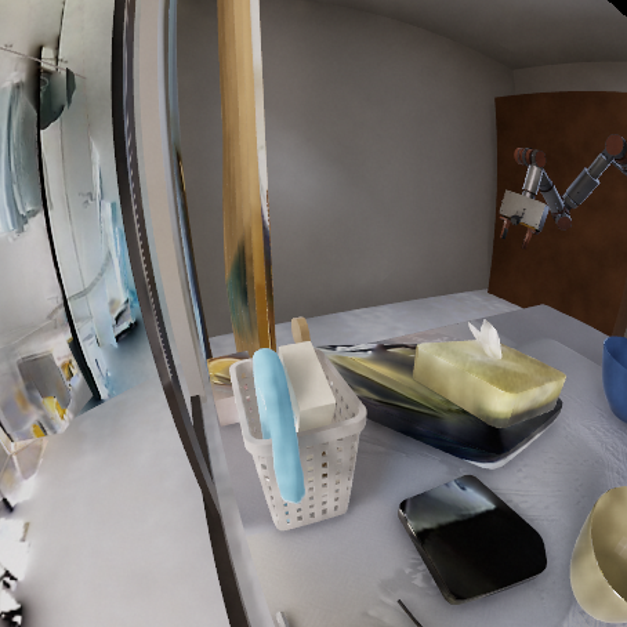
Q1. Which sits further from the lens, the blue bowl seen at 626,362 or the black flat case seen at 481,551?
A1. The blue bowl.

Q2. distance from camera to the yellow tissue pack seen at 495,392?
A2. 29.7cm.

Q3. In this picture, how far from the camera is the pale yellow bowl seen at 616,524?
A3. 15.2cm.

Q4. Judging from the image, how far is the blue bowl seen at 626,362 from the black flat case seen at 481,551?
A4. 44.3cm.

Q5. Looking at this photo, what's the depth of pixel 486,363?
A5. 33.7cm.

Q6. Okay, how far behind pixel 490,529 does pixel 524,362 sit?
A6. 13.5cm.

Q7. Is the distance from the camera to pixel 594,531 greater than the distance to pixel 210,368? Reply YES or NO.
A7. NO.

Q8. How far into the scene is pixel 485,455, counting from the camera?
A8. 27.6cm.

